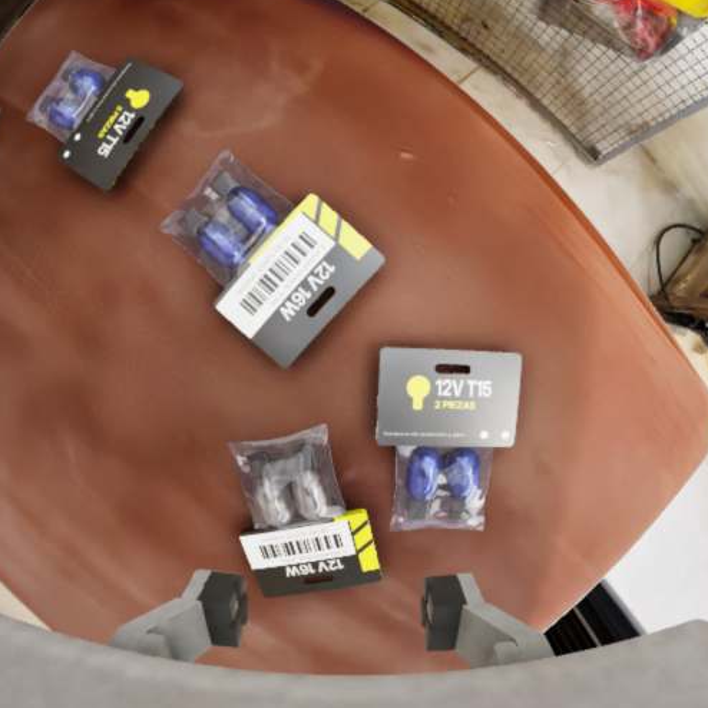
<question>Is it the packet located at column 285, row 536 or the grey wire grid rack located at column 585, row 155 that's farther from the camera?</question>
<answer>It would be the grey wire grid rack.</answer>
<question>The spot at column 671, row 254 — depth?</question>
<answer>Somewhere near 99.1 cm.</answer>
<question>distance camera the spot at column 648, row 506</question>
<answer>Roughly 18.3 cm from the viewpoint.</answer>
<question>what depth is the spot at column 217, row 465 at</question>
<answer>The depth is 18.0 cm.</answer>
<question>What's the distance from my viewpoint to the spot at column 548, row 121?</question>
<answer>About 95.4 cm from the camera.</answer>
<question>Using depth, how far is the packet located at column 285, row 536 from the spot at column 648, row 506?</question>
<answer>~19.0 cm</answer>
